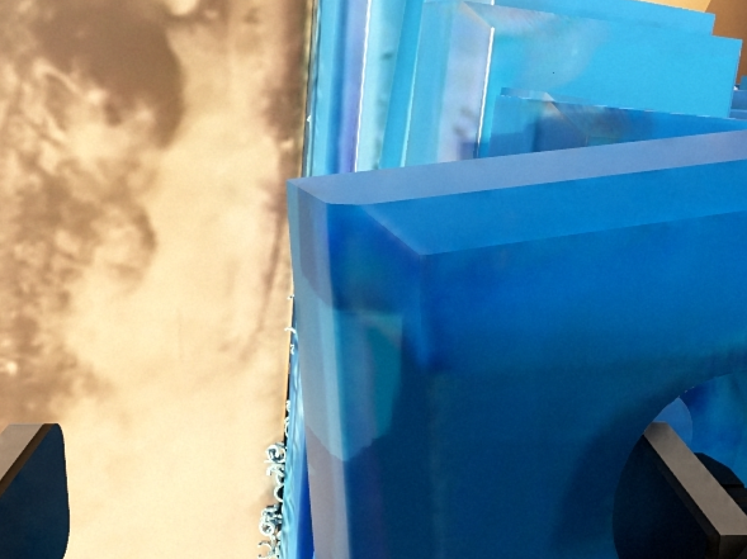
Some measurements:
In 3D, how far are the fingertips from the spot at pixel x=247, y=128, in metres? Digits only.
0.256

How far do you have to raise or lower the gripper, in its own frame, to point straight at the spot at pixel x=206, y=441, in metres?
0.106 down

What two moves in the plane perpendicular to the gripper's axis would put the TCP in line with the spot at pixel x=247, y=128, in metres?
0.038 left and 0.030 up

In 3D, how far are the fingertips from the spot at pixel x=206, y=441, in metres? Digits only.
0.273

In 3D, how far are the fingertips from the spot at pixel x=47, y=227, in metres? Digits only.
0.248

